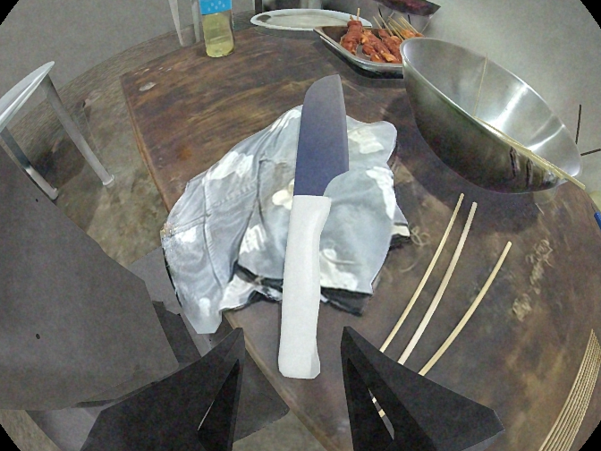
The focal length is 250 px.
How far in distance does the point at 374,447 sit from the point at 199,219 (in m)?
0.19

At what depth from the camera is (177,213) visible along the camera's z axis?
19.8 centimetres

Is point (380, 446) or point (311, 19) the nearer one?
point (380, 446)

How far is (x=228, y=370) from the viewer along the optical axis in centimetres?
7.5

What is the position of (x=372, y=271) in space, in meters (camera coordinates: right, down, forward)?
(0.050, 0.032, 0.164)

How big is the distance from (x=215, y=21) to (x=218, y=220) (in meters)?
0.38

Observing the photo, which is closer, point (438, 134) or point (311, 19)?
point (438, 134)

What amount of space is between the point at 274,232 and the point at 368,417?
0.409 ft

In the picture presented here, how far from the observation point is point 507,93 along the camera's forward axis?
0.23 metres

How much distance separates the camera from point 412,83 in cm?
18.3

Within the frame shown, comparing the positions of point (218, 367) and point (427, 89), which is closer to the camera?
point (218, 367)

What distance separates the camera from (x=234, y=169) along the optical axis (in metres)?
0.21

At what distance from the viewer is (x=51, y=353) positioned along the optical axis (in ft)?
0.29

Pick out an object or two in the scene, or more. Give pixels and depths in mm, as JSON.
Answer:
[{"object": "kitchen knife", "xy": [304, 227], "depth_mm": 159}, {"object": "plastic bottle", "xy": [212, 13], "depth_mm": 295}, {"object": "skewer", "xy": [442, 351], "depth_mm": 143}]

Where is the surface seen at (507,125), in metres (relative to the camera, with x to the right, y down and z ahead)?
(0.299, -0.144, 0.249)

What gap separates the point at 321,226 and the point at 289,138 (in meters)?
0.09

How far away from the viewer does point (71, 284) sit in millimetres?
157

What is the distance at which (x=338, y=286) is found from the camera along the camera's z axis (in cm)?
16.0
